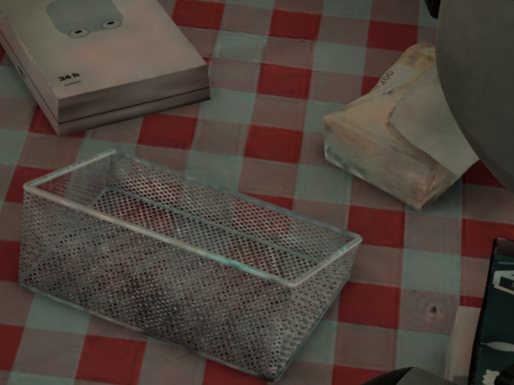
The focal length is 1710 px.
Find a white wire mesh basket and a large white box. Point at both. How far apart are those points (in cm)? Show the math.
White wire mesh basket: pixel (302, 277), depth ≈ 104.6 cm
Large white box: pixel (84, 43), depth ≈ 131.3 cm
Offset in the image plane ≈ 22.5 cm
Depth offset = 131.3 − 104.6 = 26.7 cm
Straight-line distance = √(offset in the image plane² + depth offset²) = √(22.5² + 26.7²) = 34.9 cm
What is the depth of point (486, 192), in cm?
125.5
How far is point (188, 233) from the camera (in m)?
1.198
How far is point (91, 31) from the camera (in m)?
1.326
